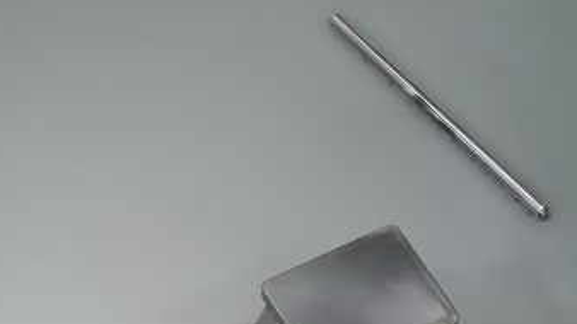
camera depth of the point at (311, 277):
15 ft
sensor-to-point at (347, 26) distance:
16 ft
the thin metal tube at (504, 173) depth value:
16 ft
sensor-to-point at (383, 243) distance:
15 ft
